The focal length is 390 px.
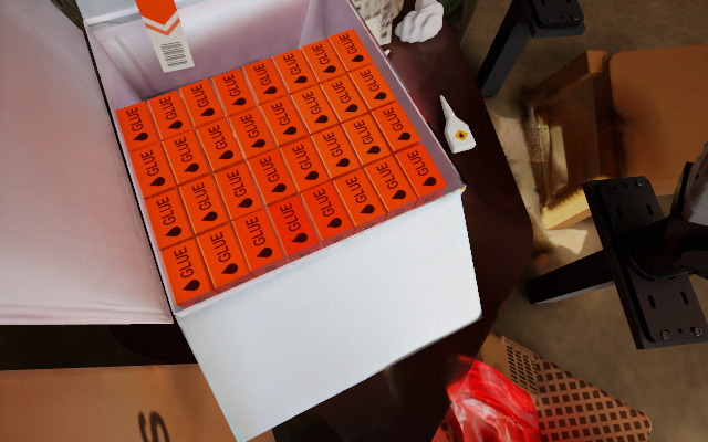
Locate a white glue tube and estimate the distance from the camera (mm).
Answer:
(454, 136), 519 mm

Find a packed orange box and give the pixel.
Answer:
(240,96)

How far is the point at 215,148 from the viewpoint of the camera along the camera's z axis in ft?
0.91

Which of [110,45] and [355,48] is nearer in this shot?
[355,48]

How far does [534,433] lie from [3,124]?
0.55m

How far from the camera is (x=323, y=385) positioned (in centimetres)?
25.4

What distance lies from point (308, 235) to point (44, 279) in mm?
138

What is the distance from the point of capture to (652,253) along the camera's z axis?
16.82 inches

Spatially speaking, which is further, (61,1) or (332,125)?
(61,1)

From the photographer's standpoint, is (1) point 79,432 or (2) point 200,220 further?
(2) point 200,220

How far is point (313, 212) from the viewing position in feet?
0.87

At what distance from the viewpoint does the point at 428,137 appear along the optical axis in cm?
29.3

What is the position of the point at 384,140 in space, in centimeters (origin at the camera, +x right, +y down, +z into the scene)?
(2.3, -6.0, 29.1)

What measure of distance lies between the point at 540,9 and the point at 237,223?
1.929 ft

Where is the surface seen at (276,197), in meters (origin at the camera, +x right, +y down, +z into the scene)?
(-0.053, -0.016, 0.267)

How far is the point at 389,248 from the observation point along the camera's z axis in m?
0.26

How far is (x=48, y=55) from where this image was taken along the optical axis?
0.24m

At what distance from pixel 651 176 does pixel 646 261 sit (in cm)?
26.7

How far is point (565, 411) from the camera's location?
1.679 feet
